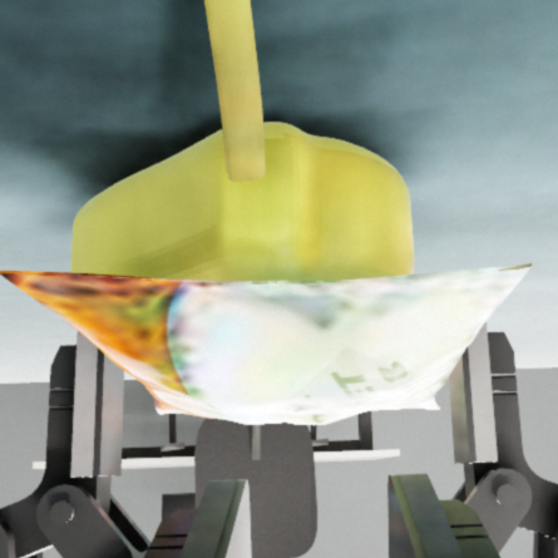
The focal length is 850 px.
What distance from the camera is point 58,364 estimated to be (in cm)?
20.9

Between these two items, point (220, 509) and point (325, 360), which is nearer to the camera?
point (220, 509)

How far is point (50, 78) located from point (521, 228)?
0.524 ft

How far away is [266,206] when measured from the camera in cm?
16.7

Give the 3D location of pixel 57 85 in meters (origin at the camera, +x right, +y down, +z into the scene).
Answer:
(-0.042, -0.037, 0.165)

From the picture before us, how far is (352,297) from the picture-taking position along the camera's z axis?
165 millimetres

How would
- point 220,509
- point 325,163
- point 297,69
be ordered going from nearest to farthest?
point 220,509, point 297,69, point 325,163

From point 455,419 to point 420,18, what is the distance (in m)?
0.11

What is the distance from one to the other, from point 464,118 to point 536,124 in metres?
0.02

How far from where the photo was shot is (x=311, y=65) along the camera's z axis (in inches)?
6.18

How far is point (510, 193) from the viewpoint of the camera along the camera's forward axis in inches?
9.08

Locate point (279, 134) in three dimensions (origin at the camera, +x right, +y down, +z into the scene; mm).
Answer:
(0, -29, 172)

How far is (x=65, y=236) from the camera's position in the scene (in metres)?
0.26

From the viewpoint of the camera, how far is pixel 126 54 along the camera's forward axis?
0.15m

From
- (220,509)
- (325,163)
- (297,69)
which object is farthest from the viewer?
(325,163)

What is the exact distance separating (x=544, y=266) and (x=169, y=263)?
181 mm

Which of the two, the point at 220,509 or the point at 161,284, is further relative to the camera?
the point at 161,284

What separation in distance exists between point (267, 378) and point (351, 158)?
51 mm

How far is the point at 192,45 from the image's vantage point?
149 mm

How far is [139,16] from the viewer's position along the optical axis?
0.14 meters

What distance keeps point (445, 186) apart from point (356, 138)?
1.69 inches

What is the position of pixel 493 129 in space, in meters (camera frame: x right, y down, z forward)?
(0.048, -0.034, 0.187)
